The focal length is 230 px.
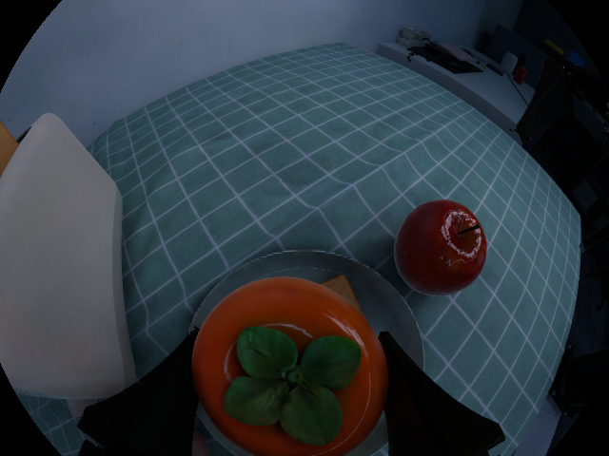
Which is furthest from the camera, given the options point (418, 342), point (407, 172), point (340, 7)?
point (340, 7)

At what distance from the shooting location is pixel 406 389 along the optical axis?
2.41 inches

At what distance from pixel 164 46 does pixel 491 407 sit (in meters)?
0.724

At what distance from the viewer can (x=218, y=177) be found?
0.249 metres

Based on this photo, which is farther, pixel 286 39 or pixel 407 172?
pixel 286 39

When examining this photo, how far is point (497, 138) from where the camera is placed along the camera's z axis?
31.7 cm

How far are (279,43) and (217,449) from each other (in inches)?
28.67

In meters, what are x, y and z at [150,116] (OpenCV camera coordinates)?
(-0.291, -0.211, 0.330)

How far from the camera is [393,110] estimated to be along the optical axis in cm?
32.4

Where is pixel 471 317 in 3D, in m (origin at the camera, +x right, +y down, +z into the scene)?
(0.163, 0.088, 0.170)

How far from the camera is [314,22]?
440 millimetres

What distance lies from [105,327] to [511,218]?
45.5 cm

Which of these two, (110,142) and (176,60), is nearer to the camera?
(110,142)

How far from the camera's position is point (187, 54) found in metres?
0.337

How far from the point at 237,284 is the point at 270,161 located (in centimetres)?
14.8

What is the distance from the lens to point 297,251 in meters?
0.180

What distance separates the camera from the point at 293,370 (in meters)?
0.071
